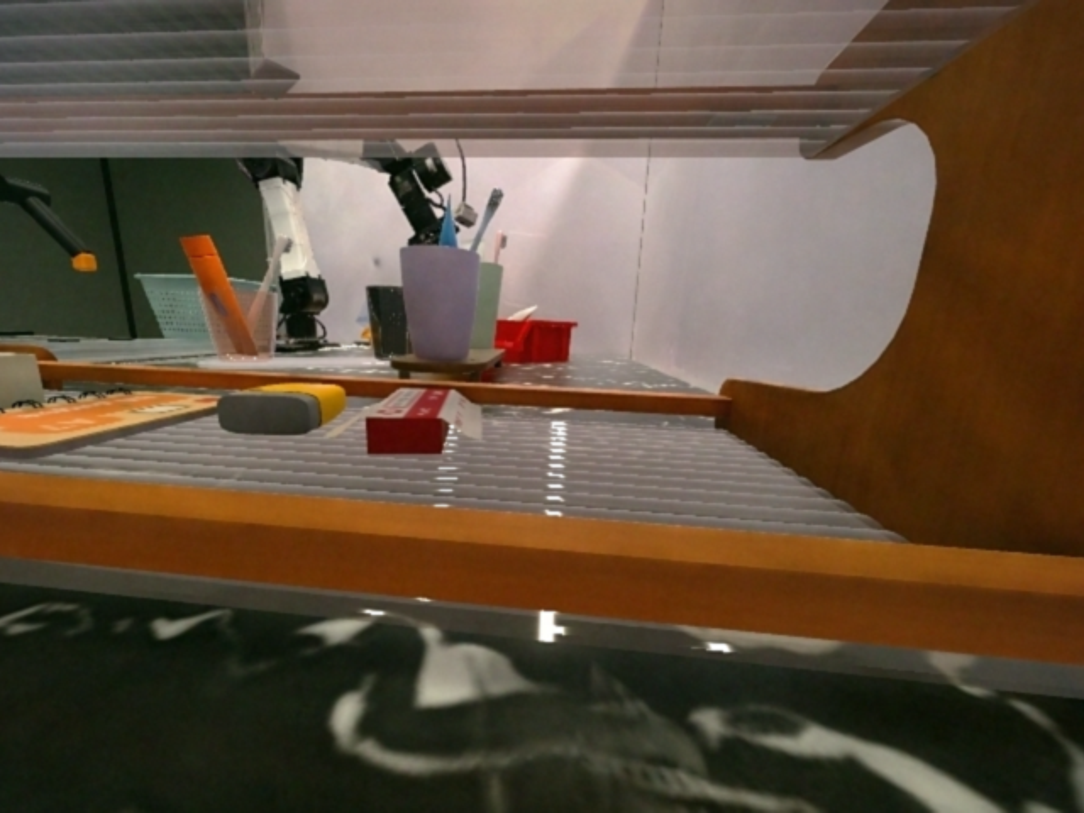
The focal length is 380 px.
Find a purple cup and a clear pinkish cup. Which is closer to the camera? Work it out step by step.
Purple cup: at (439, 327), depth ≈ 36.0 cm
Clear pinkish cup: at (248, 310), depth ≈ 47.6 cm
Comparison: 36.0 < 47.6
Answer: purple cup
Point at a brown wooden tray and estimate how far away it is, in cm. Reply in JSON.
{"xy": [403, 365], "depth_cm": 36.0}
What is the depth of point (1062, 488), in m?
0.075
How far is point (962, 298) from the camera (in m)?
0.096
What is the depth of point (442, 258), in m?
0.343
